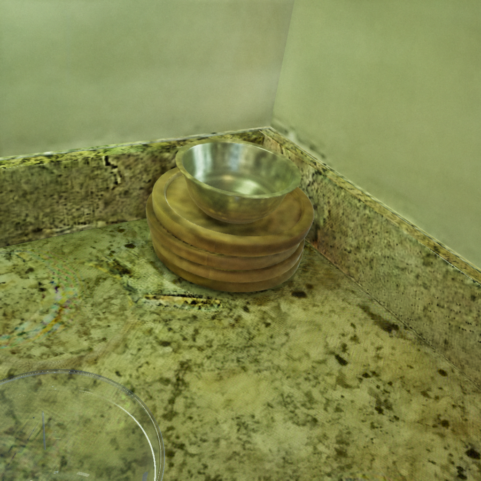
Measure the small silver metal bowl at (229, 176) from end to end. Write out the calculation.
Actual size ≈ 12.4 cm
Opposite edges: (185, 181), (300, 181)
Size in pixels = 300 - 185 = 115 px
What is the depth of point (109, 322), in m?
0.577
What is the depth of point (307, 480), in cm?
46.0
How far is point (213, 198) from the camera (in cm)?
58.7
